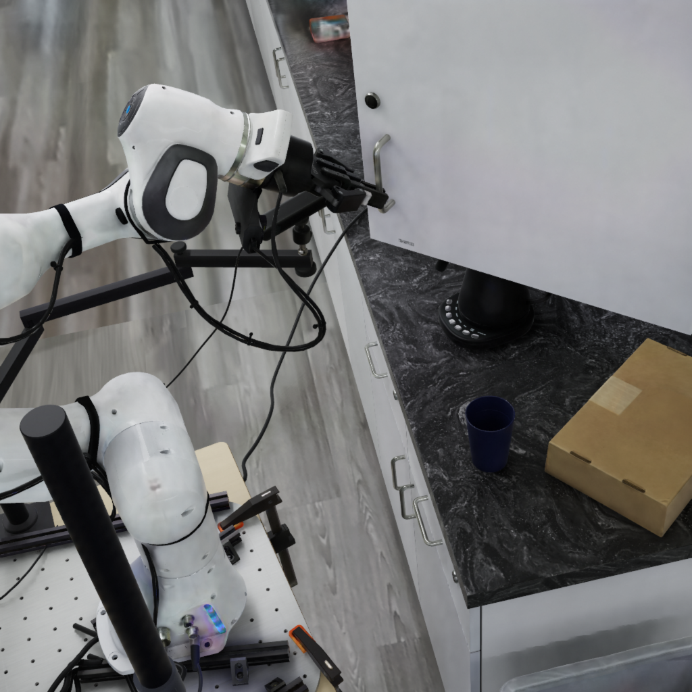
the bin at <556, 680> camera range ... 147 centimeters
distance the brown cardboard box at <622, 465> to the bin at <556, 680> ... 36 centimeters
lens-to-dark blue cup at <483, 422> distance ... 159 centimeters
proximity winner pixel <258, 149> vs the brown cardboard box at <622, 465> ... Pixel <258, 149>
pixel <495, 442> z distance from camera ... 152 centimeters
